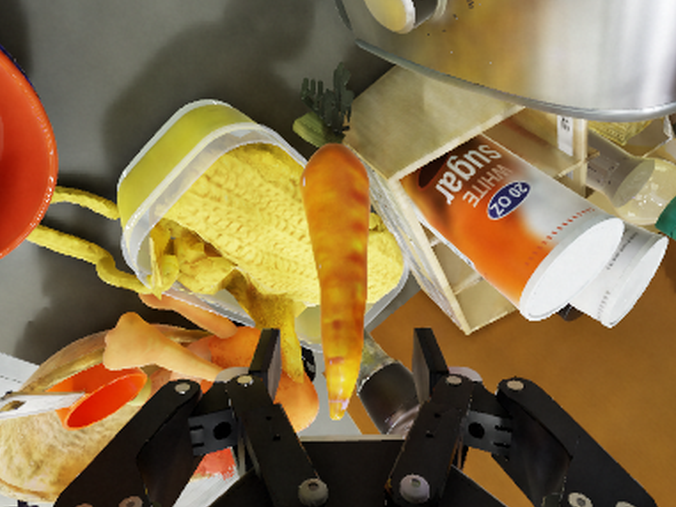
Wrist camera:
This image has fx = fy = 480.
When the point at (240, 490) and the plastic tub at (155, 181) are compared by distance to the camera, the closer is the point at (240, 490).
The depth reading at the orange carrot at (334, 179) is 249 mm.
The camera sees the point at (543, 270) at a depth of 260 mm.
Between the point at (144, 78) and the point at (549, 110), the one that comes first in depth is the point at (549, 110).
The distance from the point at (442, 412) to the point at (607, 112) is 141 mm.
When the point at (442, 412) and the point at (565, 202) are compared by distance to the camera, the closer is the point at (442, 412).
